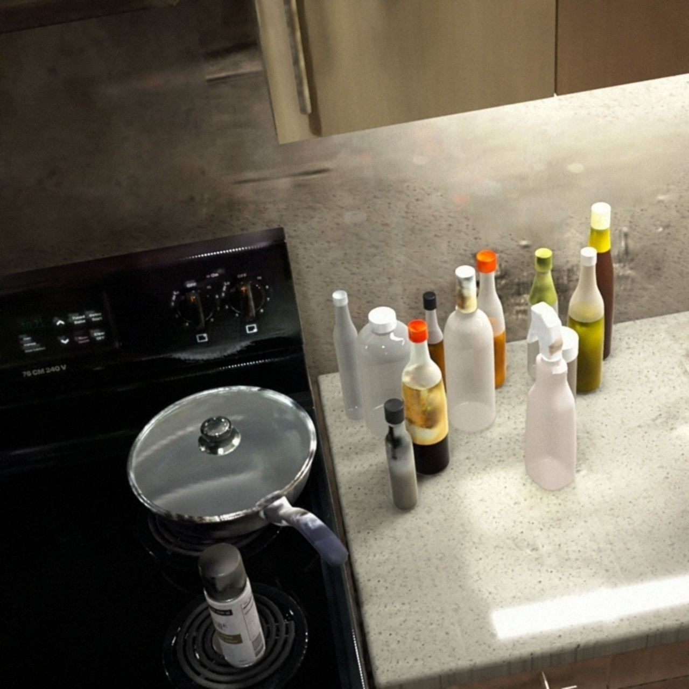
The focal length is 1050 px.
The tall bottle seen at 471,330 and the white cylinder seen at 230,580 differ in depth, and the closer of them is the white cylinder.
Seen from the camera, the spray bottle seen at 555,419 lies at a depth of 4.6 ft.
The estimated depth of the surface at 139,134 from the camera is 4.7 ft.
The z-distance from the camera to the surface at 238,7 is 4.4 ft.
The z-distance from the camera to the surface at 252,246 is 4.8 ft.
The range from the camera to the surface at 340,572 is 4.5 ft.
